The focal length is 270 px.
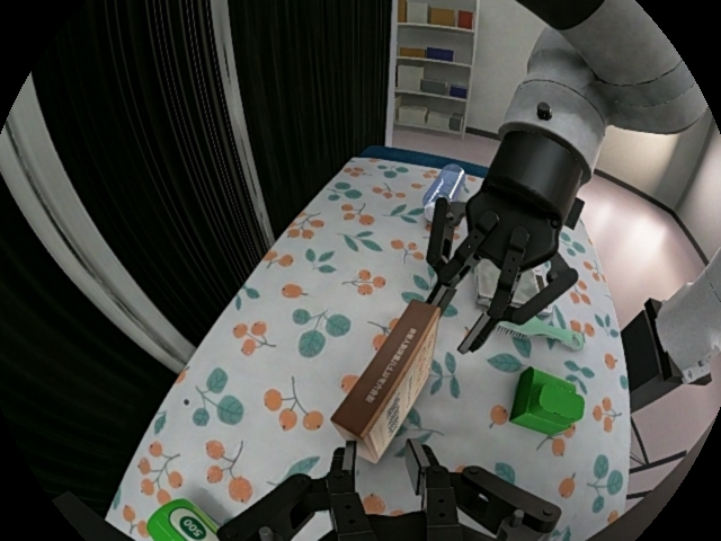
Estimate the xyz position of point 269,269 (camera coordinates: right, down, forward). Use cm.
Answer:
(-13.5, -0.1, 38.1)

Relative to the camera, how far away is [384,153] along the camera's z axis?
0.67 m

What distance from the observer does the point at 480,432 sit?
21.9 centimetres

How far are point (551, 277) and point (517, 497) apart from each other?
0.14 metres

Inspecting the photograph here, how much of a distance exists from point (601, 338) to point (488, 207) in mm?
314

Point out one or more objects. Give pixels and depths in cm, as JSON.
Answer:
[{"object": "light green brush", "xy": [532, 325], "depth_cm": 28.3}, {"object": "green toy block", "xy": [558, 411], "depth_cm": 17.2}, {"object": "blue plastic water bottle", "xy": [451, 178], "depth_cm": 46.3}]

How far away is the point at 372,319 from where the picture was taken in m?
0.32

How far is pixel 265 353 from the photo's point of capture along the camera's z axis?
0.951 ft

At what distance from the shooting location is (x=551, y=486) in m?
0.16

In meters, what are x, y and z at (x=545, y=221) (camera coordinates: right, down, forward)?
(0.134, -0.035, 0.157)

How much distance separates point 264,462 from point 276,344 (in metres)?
0.14

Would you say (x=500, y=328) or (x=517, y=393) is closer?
(x=517, y=393)

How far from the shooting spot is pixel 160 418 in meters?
0.22

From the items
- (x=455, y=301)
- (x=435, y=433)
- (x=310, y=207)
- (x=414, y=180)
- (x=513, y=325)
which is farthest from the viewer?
(x=414, y=180)

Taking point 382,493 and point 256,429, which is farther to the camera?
point 256,429

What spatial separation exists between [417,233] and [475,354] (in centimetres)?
22.3

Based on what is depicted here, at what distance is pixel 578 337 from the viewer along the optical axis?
27.6cm

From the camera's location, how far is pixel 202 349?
11.29 inches
